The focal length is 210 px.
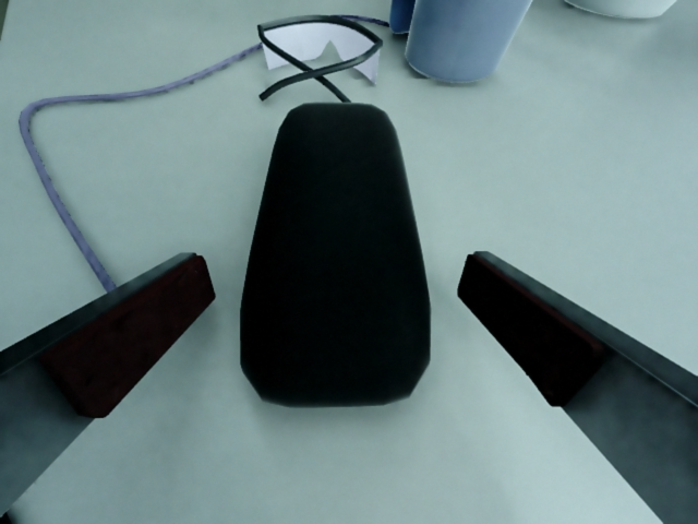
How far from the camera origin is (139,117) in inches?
5.32

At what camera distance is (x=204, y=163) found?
0.387 feet

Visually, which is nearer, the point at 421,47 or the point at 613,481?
the point at 613,481

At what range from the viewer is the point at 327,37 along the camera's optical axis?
163mm

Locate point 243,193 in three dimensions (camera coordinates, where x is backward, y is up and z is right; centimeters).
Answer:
(-10.9, 3.5, -5.4)

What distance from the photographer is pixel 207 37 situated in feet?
0.621

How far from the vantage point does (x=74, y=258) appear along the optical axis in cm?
9.0

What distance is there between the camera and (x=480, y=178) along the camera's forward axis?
0.386 ft

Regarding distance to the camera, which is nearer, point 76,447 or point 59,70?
point 76,447

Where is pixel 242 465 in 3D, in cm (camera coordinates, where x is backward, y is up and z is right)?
(-6.2, -6.0, -3.1)

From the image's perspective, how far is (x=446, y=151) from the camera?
5.02 inches

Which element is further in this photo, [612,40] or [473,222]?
[612,40]

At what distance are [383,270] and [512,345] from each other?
3.6 centimetres

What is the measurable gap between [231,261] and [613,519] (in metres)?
0.147

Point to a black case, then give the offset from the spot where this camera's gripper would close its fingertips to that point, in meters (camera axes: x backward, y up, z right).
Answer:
(352,255), offset (0.018, 0.006, 0.005)

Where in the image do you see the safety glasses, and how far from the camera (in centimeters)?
(283, 45), 15.9 centimeters

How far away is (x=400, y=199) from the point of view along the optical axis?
68mm

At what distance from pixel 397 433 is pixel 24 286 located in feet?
0.498

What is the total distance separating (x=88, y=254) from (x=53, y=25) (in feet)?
0.939
